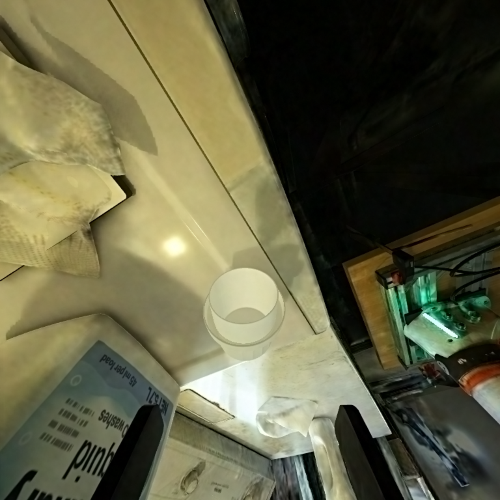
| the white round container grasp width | 6.5 cm |
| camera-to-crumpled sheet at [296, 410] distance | 49.1 cm |
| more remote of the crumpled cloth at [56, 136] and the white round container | The white round container |
